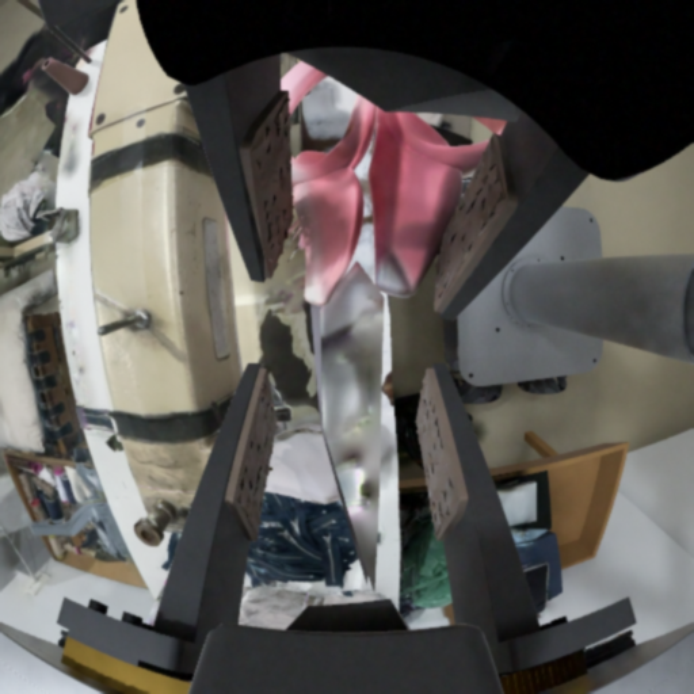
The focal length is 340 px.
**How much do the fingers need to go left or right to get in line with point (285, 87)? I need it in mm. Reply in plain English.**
To line the gripper up with point (285, 87), it needs to move 21 millimetres left.

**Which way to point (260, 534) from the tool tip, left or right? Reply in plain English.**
To line up with point (260, 534), the gripper must shift left.

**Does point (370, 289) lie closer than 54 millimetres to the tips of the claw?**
yes

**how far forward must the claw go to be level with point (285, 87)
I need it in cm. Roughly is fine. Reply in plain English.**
The along-axis distance from the fingertips to point (285, 87) works out to 5 centimetres.

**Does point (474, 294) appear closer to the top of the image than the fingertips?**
Yes.

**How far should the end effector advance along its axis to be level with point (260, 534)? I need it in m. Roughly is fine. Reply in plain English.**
The along-axis distance from the fingertips to point (260, 534) works out to 0.11 metres.

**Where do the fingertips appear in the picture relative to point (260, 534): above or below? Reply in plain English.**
In the picture, the fingertips are above point (260, 534).

